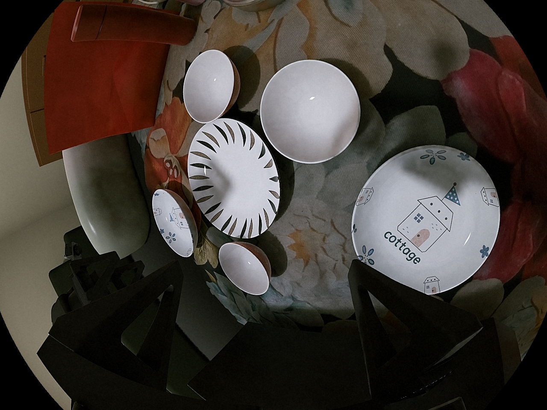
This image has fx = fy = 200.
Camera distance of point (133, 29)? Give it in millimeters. 175 mm
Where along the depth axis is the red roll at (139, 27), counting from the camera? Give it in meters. 0.178 m
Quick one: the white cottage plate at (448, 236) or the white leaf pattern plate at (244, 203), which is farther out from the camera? the white leaf pattern plate
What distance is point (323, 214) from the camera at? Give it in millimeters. 273 mm
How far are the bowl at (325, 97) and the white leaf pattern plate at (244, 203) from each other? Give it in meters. 0.208 m
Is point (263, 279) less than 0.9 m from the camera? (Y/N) Y
